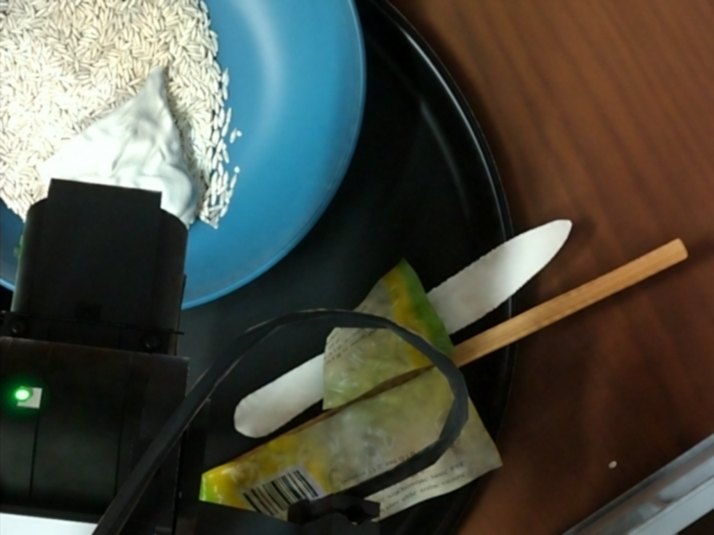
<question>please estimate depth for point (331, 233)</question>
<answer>About 922 millimeters</answer>
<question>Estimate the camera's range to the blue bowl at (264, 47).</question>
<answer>About 917 millimeters</answer>
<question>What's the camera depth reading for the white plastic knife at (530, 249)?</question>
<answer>About 907 millimeters</answer>
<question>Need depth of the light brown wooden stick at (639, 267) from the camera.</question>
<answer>About 900 millimeters</answer>
